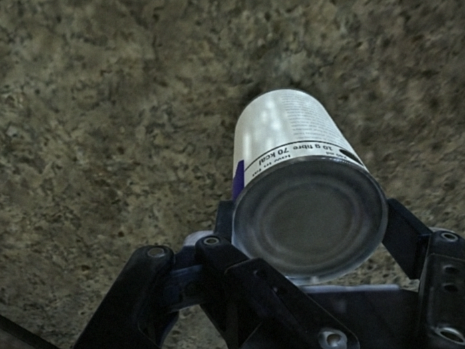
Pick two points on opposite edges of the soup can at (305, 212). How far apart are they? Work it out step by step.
Actual span ~ 12.1 cm
Edge pixels: (237, 117), (348, 273)
Span in the image = sqrt((348 - 237)**2 + (273 - 117)**2) = 191 px
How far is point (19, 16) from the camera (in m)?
0.227
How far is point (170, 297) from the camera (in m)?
0.108
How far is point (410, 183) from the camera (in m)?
0.295
